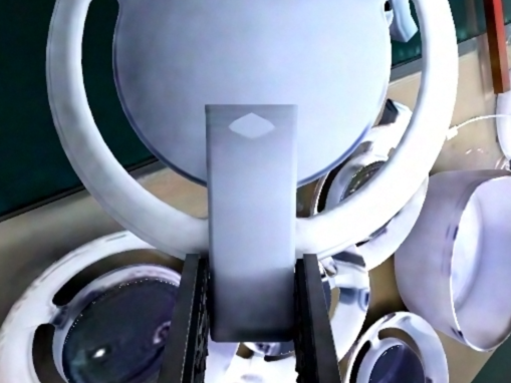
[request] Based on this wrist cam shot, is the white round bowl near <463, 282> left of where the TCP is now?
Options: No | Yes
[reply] No
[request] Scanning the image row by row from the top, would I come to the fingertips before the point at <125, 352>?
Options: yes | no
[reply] yes
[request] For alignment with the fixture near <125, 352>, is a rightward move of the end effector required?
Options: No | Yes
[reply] No
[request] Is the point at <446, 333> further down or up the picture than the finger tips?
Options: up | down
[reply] down
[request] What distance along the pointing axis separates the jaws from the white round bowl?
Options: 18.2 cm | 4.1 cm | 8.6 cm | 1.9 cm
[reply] 18.2 cm
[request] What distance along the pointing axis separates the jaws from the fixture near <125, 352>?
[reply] 2.2 cm
